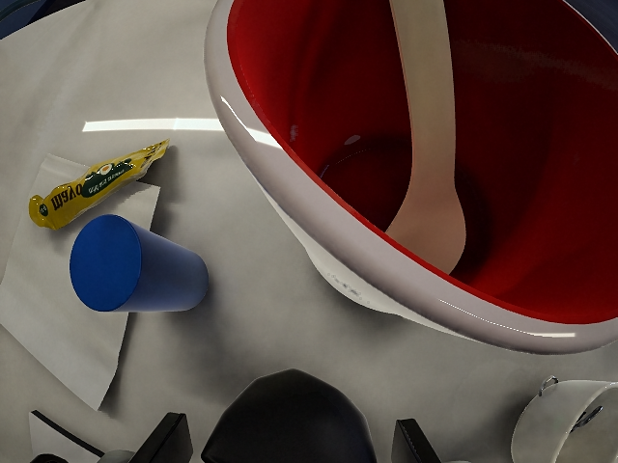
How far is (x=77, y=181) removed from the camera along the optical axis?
128mm

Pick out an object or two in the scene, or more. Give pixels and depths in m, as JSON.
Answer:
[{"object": "spoon", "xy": [433, 209], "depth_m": 0.089}, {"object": "yellow packet", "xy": [101, 179], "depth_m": 0.129}, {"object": "blue cylinder", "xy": [154, 276], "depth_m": 0.081}]

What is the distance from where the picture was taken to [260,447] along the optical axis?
2.90 inches

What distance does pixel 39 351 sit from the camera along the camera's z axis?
111 millimetres

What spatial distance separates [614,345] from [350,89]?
0.765 feet

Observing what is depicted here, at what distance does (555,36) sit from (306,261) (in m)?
0.127

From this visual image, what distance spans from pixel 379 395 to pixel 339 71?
0.427 feet

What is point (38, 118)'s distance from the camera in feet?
0.524

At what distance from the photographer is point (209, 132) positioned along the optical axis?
0.150 metres

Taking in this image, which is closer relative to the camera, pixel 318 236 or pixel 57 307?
pixel 318 236

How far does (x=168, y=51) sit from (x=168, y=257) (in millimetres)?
162

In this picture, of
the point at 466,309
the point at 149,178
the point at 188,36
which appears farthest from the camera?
the point at 188,36

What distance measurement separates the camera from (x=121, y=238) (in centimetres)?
7.6

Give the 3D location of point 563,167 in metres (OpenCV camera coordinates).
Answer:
(0.079, -0.020, 0.068)

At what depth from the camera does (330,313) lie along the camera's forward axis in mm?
128

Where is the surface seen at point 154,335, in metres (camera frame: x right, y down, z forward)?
(-0.075, 0.050, 0.125)

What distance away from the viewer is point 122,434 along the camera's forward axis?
4.39 inches

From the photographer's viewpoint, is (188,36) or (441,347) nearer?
(441,347)
